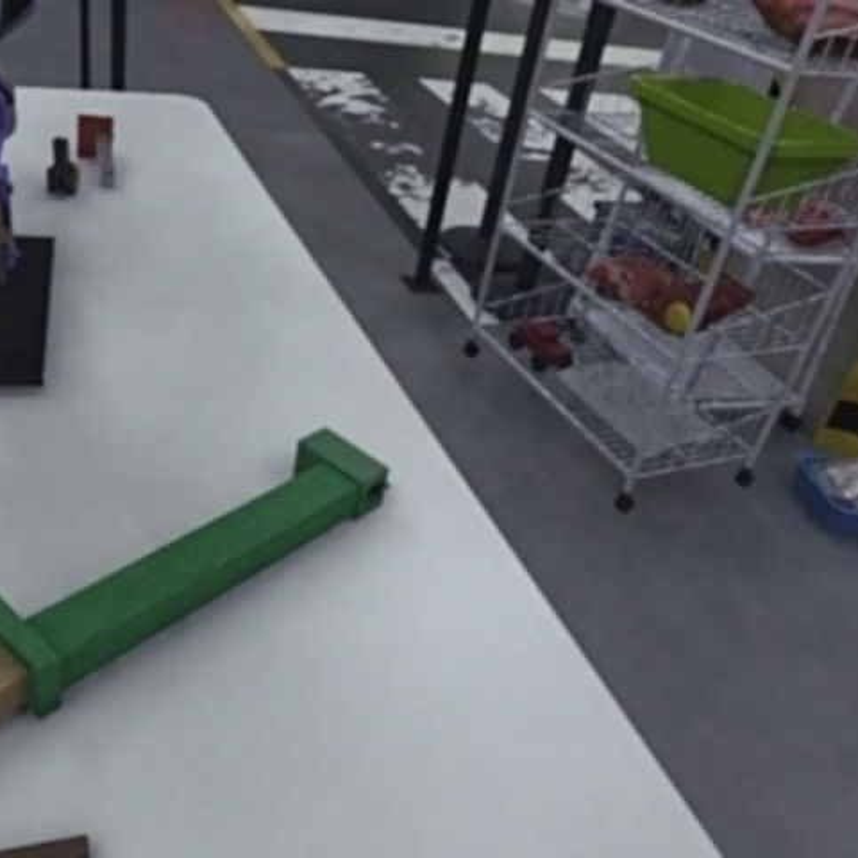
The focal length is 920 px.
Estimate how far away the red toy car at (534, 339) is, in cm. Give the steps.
Actual size ≈ 15.5 cm
Edges: (518, 323), (564, 369)
Size in the image = sqrt((564 - 518)^2 + (369 - 323)^2) = 65 px
Distance from the camera = focal length * actual size / size in the image = 920 * 15.5 / 65 = 219.4 cm
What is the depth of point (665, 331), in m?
1.730
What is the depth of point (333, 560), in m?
0.533
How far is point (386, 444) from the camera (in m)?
0.637
